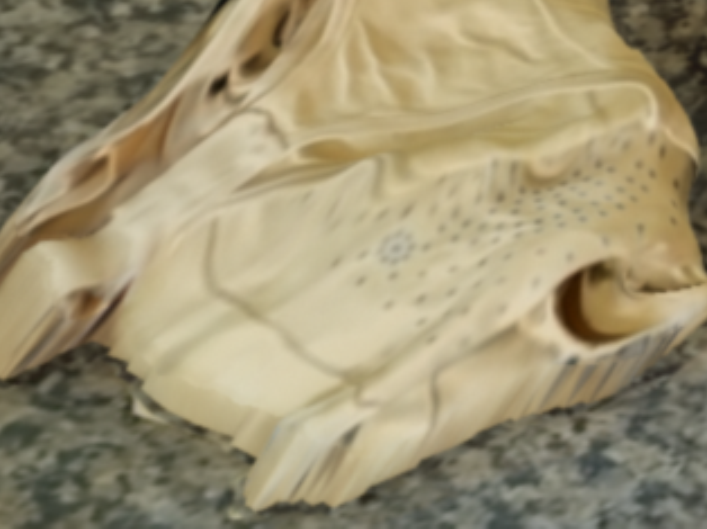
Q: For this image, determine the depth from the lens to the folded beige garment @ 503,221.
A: 181 centimeters
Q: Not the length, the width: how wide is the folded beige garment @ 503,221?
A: 22 centimeters
